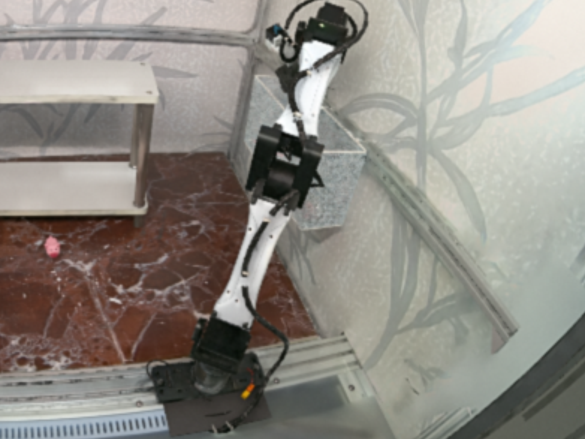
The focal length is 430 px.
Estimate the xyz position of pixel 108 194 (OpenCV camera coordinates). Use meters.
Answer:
(-0.427, -0.059, 0.931)

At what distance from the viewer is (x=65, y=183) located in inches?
35.97

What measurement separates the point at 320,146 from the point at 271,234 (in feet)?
0.493

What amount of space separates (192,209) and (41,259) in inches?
16.17

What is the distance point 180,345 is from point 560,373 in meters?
0.680

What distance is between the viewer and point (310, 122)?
0.582 m

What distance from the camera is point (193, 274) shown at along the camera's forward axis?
91.1 centimetres

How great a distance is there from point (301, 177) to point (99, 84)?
46.4 cm

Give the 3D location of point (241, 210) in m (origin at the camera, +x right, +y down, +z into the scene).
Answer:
(-0.135, -0.024, 1.135)

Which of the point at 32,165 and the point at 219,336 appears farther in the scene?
the point at 32,165

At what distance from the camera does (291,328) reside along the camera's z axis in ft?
2.884

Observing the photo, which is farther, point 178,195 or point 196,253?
point 178,195

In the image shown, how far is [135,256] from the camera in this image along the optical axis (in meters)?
0.897

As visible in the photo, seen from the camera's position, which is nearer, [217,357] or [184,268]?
[217,357]

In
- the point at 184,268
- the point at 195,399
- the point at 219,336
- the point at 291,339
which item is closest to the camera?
the point at 219,336

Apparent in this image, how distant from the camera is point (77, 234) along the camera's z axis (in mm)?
891

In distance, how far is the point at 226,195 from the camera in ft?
3.830

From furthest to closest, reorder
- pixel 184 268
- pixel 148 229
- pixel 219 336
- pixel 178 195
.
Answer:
1. pixel 178 195
2. pixel 148 229
3. pixel 184 268
4. pixel 219 336

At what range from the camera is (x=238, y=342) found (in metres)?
0.638

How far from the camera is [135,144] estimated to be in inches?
39.03

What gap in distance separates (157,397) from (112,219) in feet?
1.597

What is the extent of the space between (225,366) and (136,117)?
2.028ft

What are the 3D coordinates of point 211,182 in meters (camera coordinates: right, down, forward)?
(-0.229, -0.107, 1.197)
